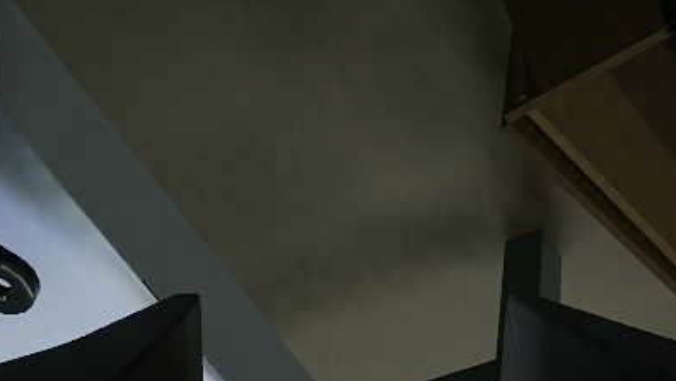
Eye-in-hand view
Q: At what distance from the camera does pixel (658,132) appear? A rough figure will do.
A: 0.72 meters
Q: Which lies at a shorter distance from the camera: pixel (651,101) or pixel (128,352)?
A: Pixel (128,352)
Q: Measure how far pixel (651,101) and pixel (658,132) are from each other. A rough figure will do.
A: 0.03 meters
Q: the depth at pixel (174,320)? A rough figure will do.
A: 0.10 meters
